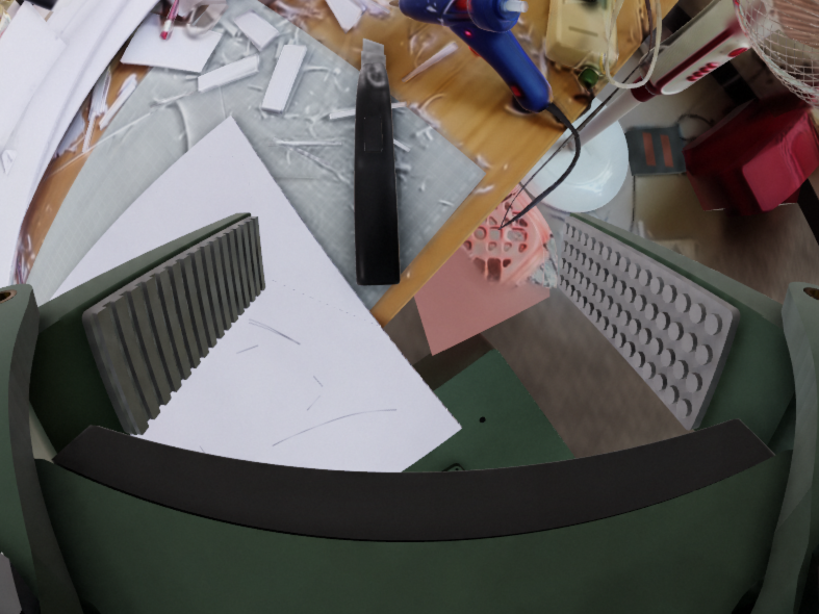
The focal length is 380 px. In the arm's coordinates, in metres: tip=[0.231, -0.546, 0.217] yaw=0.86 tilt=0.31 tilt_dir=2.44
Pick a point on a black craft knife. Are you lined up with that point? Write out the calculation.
Black craft knife: pixel (368, 135)
Where the gripper would land: (409, 252)
Gap right in the picture ≈ -0.028 m
Gap up in the picture ≈ 0.077 m
Picture right, in the arm's axes = (cos(yaw), sin(yaw)) = (cos(0.86), sin(0.86)) = (0.652, 0.758)
Picture up, in the arm's axes = (-sin(yaw), cos(yaw)) = (-0.758, 0.652)
Move = gap right · picture right + gap up · picture up = -0.028 · (0.652, 0.758) + 0.077 · (-0.758, 0.652) = (-0.077, 0.029) m
New position = tip + move = (0.231, -0.546) + (-0.077, 0.029) = (0.154, -0.517) m
Length of the move = √((-0.077)² + 0.029²) = 0.082 m
Lined up (within 0.02 m)? 0.082 ≥ 0.02, so no
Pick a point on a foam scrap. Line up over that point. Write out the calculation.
Foam scrap: pixel (278, 86)
Where the gripper would land: (409, 252)
Gap right in the picture ≈ -0.101 m
Gap up in the picture ≈ 0.125 m
Picture right, in the arm's axes = (cos(yaw), sin(yaw)) = (cos(0.86), sin(0.86)) = (0.652, 0.758)
Picture up, in the arm's axes = (-sin(yaw), cos(yaw)) = (-0.758, 0.652)
Move = gap right · picture right + gap up · picture up = -0.101 · (0.652, 0.758) + 0.125 · (-0.758, 0.652) = (-0.161, 0.005) m
New position = tip + move = (0.231, -0.546) + (-0.161, 0.005) = (0.070, -0.541) m
Length of the move = √((-0.161)² + 0.005²) = 0.161 m
Lined up before moving (within 0.02 m)? 0.161 ≥ 0.02, so no
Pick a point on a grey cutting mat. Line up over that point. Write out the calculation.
Grey cutting mat: pixel (320, 192)
Where the gripper would land: (409, 252)
Gap right in the picture ≈ -0.064 m
Gap up in the picture ≈ 0.042 m
Picture right, in the arm's axes = (cos(yaw), sin(yaw)) = (cos(0.86), sin(0.86)) = (0.652, 0.758)
Picture up, in the arm's axes = (-sin(yaw), cos(yaw)) = (-0.758, 0.652)
Move = gap right · picture right + gap up · picture up = -0.064 · (0.652, 0.758) + 0.042 · (-0.758, 0.652) = (-0.074, -0.021) m
New position = tip + move = (0.231, -0.546) + (-0.074, -0.021) = (0.157, -0.567) m
Length of the move = √((-0.074)² + (-0.021)²) = 0.077 m
Lined up before moving (within 0.02 m)? 0.077 ≥ 0.02, so no
